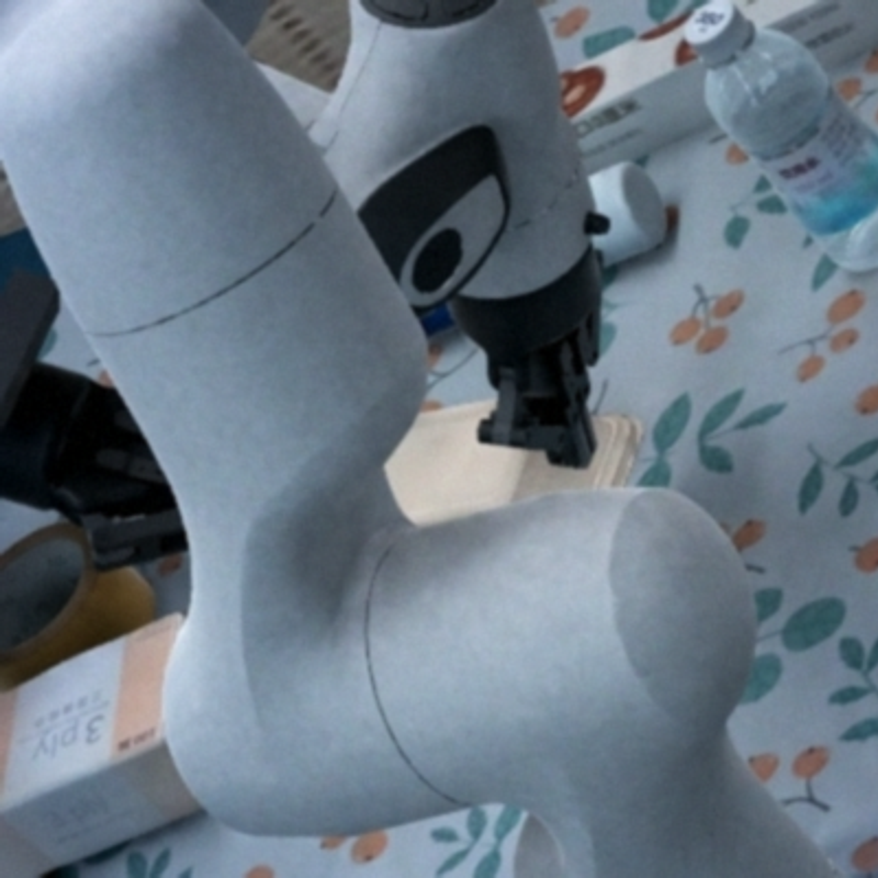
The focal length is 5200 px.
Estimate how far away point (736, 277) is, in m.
2.697
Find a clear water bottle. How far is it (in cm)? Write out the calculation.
Pixel: (846, 187)
Edge pixels: (770, 182), (855, 112)
Apparent size = √((855 - 770)² + (182 - 112)²) = 110 px
True size ≈ 5.5 cm
Distance = focal length · true size / apparent size = 5200 · 5.5 / 110 = 260.0 cm
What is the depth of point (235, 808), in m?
2.028
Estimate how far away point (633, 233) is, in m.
2.730
